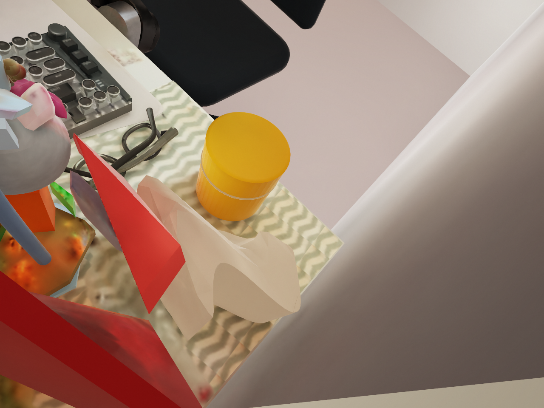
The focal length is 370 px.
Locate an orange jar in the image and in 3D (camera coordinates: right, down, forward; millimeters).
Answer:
(207, 195), at (-78, -11, 446)

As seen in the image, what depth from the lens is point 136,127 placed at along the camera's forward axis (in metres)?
0.494

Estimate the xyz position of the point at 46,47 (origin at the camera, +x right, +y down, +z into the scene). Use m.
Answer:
(-0.287, -0.198, 0.468)

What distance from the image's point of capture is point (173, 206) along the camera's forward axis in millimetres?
303

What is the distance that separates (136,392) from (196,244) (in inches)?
4.98

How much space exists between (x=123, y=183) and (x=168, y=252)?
0.065 meters

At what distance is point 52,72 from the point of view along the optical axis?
46.6 centimetres

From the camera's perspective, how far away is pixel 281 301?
357 mm

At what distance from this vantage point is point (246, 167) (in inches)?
15.63

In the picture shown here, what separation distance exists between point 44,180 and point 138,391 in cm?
18.4

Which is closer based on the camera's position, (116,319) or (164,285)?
(164,285)

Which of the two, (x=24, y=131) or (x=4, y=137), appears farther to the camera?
(x=24, y=131)

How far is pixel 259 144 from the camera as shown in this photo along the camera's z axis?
0.419m

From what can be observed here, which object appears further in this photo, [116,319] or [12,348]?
[116,319]

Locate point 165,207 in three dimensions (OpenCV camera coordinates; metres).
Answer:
(-0.088, 0.003, 0.305)

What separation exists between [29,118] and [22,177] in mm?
43

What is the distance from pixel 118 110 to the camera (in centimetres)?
49.0

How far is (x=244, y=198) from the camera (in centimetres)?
42.4
